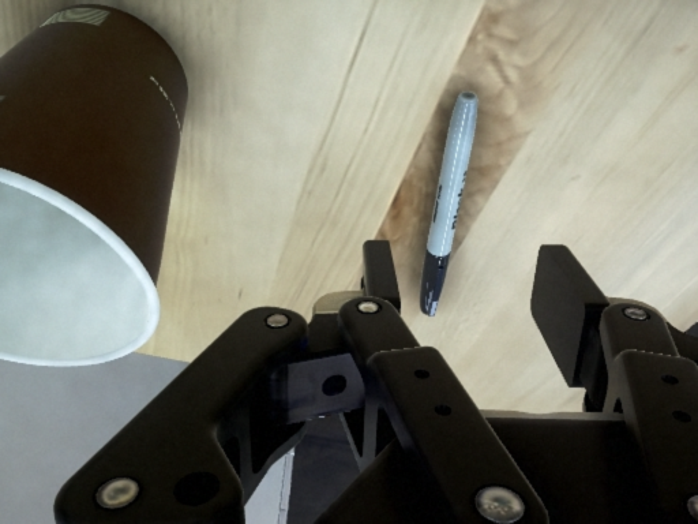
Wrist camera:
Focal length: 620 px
Sideways, where's the grey pen seen at (x=464, y=113) compared to the fingertips?
Answer:
Right by 14 millimetres
How much further along its pointing direction must the tool tip go to reach the level of the grey pen seen at (x=464, y=113)?
Answer:
About 88 millimetres
alignment move for the point at (x=109, y=44)?
Answer:
Left by 112 millimetres; up by 54 millimetres
